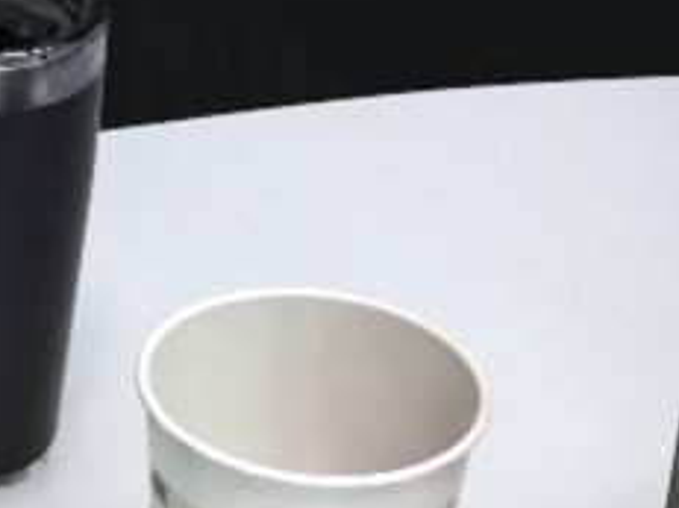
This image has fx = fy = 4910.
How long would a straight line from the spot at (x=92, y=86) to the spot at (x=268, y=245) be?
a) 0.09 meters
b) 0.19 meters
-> b) 0.19 meters
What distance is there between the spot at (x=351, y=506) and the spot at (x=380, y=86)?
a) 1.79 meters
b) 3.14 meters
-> a) 1.79 meters
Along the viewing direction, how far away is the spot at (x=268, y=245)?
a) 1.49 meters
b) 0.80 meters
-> a) 1.49 meters
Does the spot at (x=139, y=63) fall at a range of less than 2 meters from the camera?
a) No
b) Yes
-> a) No
